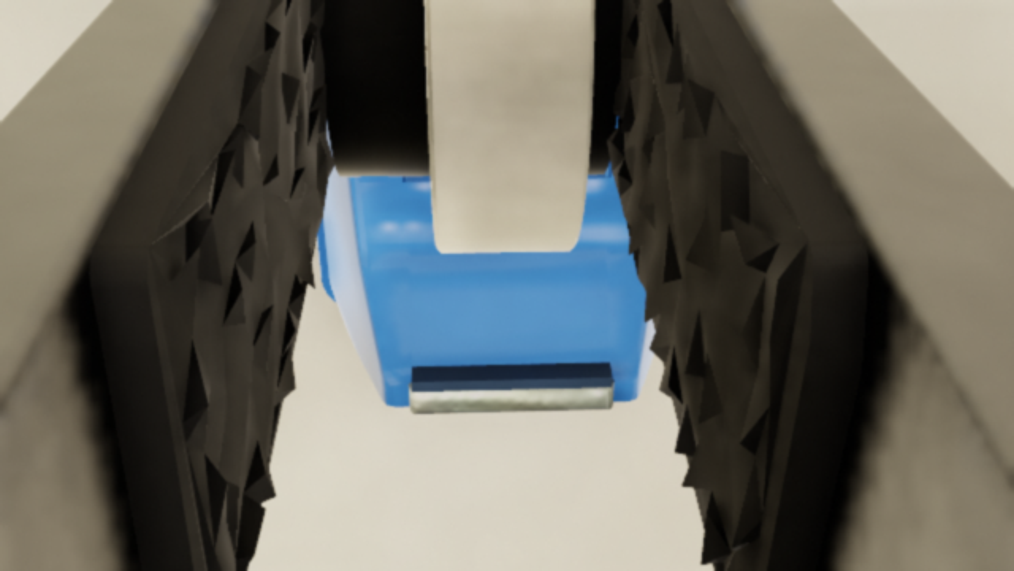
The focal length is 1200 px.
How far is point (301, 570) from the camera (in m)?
0.223
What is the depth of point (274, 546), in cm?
22.0
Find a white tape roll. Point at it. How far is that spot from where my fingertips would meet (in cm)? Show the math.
Where the fingertips would meet: at (472, 39), depth ≈ 9.0 cm
White tape roll: at (487, 65), depth ≈ 8.2 cm
Ahead = object depth - fingertip depth = 8.2 - 9.0 = -0.8 cm
Right of the fingertips ≈ 0.1 cm
Down from the fingertips ≈ 0.3 cm
Total distance = √(ahead² + right² + down²) = √((-0.8)² + 0.1² + 0.3²) = 0.9 cm
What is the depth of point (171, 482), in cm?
4.5
